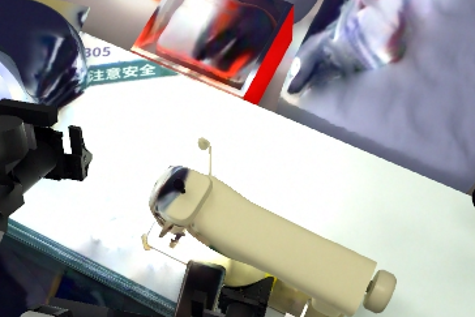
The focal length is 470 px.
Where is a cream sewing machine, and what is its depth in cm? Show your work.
Pixel: (287, 257)
Opposite edges: (158, 177), (349, 316)
Apparent size = √((349 - 158)² + (316 - 177)²) = 236 px
Physical size ≈ 43.8 cm
Depth = focal length · physical size / apparent size = 470 · 43.8 / 236 = 87.2 cm
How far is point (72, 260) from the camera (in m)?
1.094
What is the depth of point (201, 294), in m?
0.941
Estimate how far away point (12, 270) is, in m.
1.231
